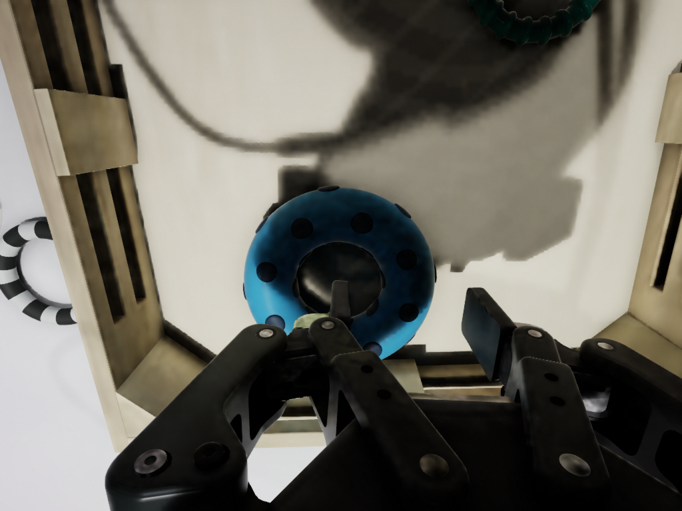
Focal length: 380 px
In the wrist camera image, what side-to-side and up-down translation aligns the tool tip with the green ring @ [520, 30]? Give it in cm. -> 4.7 cm to the right, then 11.1 cm up
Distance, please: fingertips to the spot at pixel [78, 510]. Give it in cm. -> 29.0 cm
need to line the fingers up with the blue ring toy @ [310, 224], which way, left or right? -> left
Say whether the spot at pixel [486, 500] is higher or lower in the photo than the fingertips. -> lower
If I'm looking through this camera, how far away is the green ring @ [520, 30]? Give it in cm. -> 16.3 cm
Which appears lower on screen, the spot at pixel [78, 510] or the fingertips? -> the spot at pixel [78, 510]
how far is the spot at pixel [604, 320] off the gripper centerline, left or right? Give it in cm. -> 12.0 cm to the right
